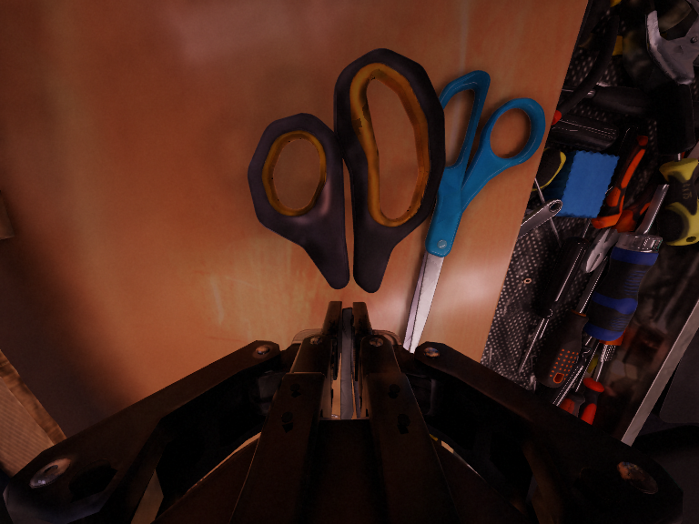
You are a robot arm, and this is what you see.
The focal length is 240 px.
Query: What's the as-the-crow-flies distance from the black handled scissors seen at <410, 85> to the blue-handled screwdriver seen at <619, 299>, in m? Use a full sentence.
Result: Between the black handled scissors seen at <410, 85> and the blue-handled screwdriver seen at <619, 299>, the distance is 0.354 m.
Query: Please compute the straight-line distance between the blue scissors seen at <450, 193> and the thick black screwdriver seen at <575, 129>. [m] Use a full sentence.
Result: The real-world distance between the blue scissors seen at <450, 193> and the thick black screwdriver seen at <575, 129> is approximately 0.197 m.
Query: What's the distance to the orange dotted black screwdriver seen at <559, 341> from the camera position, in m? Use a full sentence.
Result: The distance between the camera and the orange dotted black screwdriver seen at <559, 341> comes out to 0.310 m.
